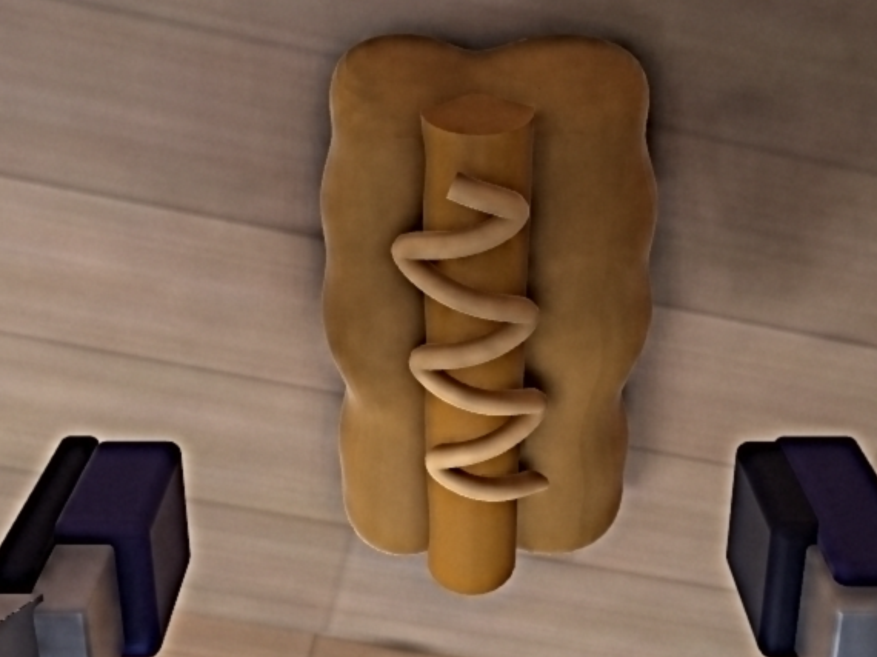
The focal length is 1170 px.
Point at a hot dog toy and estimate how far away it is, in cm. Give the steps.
Location: (456, 434)
Endpoints: (321, 314), (651, 314)
Size in pixels = 651 - 321 = 330 px
True size ≈ 5.3 cm
Distance from the camera = focal length × true size / size in pixels = 1170 × 5.3 / 330 = 18.8 cm
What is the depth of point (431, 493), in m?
0.196
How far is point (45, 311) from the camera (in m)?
0.205
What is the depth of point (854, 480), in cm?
15.4
